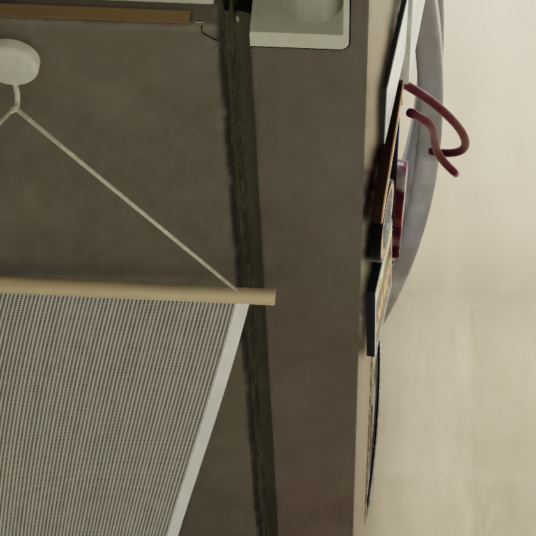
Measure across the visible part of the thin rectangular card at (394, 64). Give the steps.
Real span ~ 8.9 cm
Endpoints: (379, 132), (408, 3)
Span in the image = sqrt((408 - 379)**2 + (132 - 3)**2) = 132 px
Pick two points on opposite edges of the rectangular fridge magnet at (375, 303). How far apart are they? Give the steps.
Real span ~ 9.0 cm
Endpoints: (366, 345), (392, 229)
Span in the image = sqrt((392 - 366)**2 + (345 - 229)**2) = 119 px
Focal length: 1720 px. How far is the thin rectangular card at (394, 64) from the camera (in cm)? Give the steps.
Depth = focal length * real span / span in the image = 1720 * 8.9 / 132 = 116.0 cm
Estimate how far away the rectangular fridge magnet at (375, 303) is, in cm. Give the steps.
Depth = focal length * real span / span in the image = 1720 * 9.0 / 119 = 130.1 cm
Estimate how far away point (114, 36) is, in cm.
97.4
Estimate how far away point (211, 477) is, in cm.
143.1
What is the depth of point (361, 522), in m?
1.606
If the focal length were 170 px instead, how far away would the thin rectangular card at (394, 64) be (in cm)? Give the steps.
Depth = focal length * real span / span in the image = 170 * 8.9 / 132 = 11.5 cm
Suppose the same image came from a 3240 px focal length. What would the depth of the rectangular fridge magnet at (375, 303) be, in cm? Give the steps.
Depth = focal length * real span / span in the image = 3240 * 9.0 / 119 = 245.0 cm
